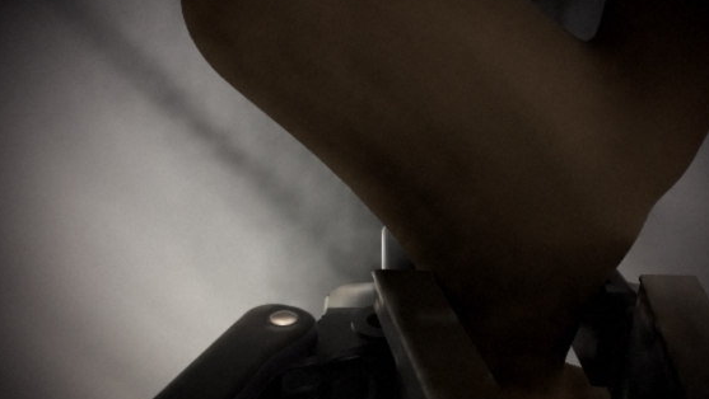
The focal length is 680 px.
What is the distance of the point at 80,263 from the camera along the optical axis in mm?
206

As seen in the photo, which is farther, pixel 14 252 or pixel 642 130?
pixel 14 252

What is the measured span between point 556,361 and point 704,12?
7.4 centimetres

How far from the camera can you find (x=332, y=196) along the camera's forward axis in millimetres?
197

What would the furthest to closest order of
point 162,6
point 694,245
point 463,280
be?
point 694,245
point 162,6
point 463,280

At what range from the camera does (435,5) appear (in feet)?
0.354

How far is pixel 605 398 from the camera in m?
0.158

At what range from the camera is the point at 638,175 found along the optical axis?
11.8cm

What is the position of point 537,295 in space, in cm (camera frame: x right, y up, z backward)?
(3.5, -1.8, -12.8)

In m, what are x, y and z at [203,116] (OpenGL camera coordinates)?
(-0.042, 0.023, -0.189)

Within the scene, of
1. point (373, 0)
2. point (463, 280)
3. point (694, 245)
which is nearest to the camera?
point (373, 0)

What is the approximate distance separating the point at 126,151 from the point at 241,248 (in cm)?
4.3

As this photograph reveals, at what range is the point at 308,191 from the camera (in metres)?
0.196

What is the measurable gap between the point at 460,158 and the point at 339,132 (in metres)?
0.021

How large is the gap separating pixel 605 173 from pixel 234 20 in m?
0.068

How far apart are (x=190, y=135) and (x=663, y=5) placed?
12.4 centimetres

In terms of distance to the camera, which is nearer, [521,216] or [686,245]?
[521,216]

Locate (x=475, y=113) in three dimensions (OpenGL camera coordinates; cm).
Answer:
(2.0, 1.4, -11.2)

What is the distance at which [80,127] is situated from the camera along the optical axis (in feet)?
0.628

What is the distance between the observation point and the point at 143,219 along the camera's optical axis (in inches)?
7.90

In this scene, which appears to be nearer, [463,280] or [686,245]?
[463,280]

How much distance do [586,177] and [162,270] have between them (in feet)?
0.443

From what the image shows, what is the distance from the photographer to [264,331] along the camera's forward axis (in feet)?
0.380
